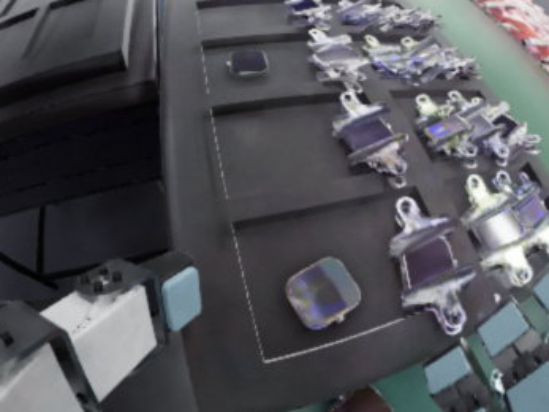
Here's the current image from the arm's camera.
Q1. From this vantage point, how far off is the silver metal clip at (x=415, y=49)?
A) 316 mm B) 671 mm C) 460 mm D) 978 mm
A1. A

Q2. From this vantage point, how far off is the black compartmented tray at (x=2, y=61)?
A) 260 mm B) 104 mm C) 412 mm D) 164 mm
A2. A

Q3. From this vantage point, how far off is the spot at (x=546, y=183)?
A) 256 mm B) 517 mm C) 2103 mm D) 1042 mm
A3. A

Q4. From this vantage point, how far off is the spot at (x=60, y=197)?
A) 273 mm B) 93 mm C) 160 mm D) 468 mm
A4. D

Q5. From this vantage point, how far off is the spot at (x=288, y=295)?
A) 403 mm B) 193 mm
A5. B

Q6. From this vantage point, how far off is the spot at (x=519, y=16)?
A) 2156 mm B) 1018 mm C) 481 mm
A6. C

